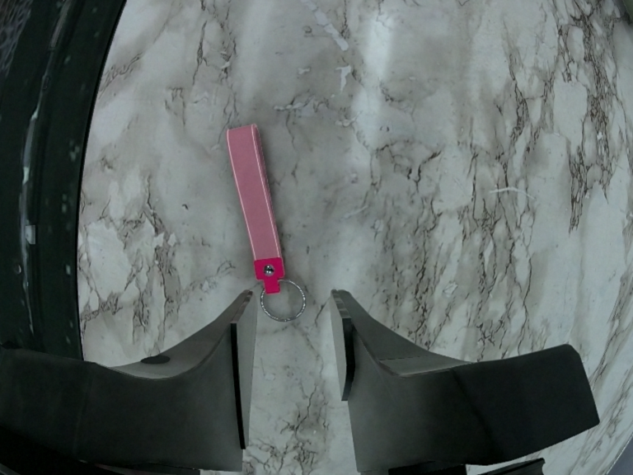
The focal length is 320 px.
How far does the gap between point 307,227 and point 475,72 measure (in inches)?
6.25

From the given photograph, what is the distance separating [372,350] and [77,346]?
10.33 inches

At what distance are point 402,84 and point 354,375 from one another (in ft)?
0.569

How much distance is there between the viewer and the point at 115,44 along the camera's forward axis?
17.8 centimetres

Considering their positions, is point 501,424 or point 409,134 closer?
point 501,424

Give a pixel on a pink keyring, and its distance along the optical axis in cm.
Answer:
[265, 266], 19.6 cm

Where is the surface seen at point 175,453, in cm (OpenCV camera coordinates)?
(-2.7, 4.2, 4.9)

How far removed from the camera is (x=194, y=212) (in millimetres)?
199

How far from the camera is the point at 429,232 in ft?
0.665

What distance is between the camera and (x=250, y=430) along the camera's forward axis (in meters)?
0.226

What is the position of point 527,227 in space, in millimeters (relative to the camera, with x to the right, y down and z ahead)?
(155, -8, 203)

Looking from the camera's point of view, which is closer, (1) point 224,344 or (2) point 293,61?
(1) point 224,344

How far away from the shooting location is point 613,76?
182mm

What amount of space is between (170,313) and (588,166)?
34.7 centimetres

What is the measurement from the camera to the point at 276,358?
0.705 ft

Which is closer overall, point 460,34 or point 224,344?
point 224,344

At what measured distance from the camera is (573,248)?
0.206 metres

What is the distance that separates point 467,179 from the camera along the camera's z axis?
0.647ft
